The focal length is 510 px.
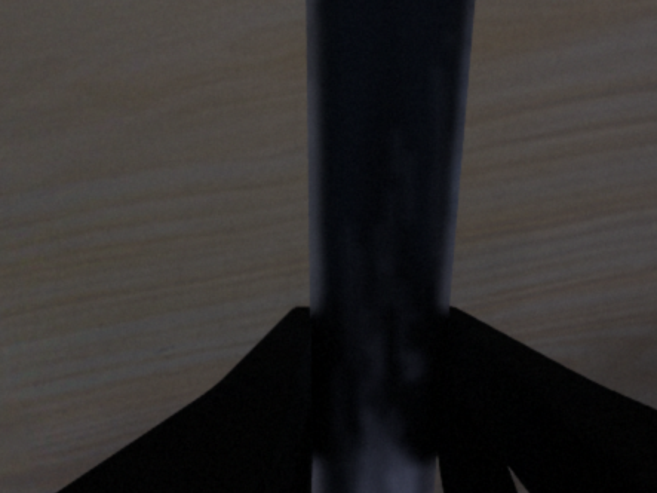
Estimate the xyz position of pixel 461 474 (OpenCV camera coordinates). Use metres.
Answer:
(0.017, 0.030, 0.064)

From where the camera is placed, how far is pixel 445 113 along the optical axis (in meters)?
0.060

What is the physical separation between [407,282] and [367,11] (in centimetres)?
3.1

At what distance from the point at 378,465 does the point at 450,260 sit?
3.1 centimetres

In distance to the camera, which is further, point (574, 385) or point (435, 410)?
point (435, 410)

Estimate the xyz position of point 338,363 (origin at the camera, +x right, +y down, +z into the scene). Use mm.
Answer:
(1, 16, 67)

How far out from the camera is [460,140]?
6.3 cm

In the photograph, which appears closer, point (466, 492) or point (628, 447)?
point (628, 447)

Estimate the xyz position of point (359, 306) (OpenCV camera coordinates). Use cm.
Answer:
(0.4, 0.8, 6.5)

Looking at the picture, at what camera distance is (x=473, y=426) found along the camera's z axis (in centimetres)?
6.8

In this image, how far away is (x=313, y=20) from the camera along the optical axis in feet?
0.195

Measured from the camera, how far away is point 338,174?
61 mm

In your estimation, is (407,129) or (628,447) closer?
(628,447)

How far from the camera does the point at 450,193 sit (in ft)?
0.208

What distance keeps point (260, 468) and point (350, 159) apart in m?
0.039

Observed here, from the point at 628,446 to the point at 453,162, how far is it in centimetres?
3.7

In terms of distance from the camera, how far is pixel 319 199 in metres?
0.064

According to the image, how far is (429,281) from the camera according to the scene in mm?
65

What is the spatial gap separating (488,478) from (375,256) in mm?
33

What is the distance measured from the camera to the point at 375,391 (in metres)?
0.067
